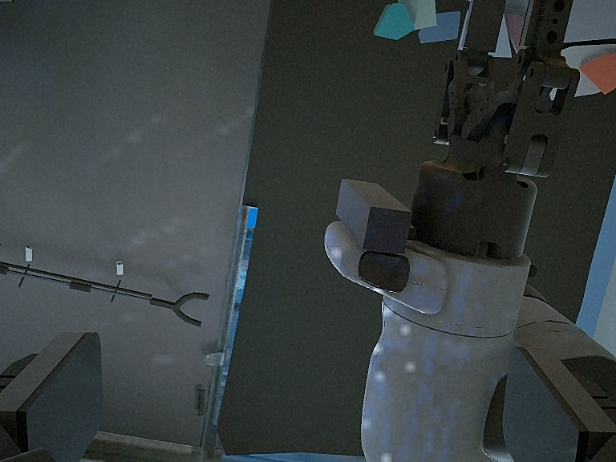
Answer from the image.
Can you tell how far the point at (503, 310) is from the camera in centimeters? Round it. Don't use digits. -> forty-two centimetres
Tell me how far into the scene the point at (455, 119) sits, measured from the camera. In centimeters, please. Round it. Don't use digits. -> forty-four centimetres
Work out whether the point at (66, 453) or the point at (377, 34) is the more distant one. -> the point at (377, 34)
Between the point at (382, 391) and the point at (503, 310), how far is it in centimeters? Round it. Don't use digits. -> nine centimetres
